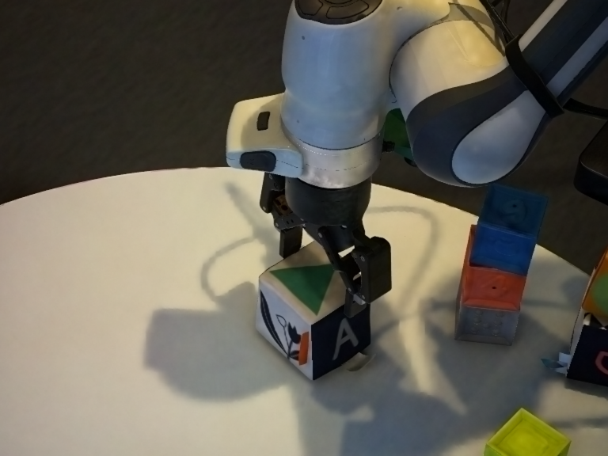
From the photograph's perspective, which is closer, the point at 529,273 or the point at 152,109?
the point at 529,273

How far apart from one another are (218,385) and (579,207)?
133.1 centimetres

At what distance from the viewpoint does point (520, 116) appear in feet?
4.404

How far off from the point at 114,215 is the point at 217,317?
16.6cm

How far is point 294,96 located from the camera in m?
1.413

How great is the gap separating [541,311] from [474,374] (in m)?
0.107

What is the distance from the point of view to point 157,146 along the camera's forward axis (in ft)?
9.430

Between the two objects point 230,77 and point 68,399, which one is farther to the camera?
point 230,77

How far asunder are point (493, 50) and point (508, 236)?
240mm

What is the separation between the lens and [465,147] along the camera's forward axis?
1.342 metres

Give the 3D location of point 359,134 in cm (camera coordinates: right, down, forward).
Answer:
(4.5, -7.6, 143.0)

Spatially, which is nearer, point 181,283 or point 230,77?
point 181,283

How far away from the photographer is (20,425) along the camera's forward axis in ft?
5.190

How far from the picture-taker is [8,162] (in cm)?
283.0

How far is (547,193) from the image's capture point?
2.854m

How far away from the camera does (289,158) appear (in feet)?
4.769

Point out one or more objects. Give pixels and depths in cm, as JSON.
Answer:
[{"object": "dark blue block", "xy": [503, 226], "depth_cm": 156.6}, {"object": "red block", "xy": [484, 278], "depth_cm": 161.2}, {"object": "grey block", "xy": [473, 325], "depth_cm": 166.5}]

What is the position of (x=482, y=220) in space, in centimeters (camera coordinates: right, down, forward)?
(15.9, -0.7, 156.6)
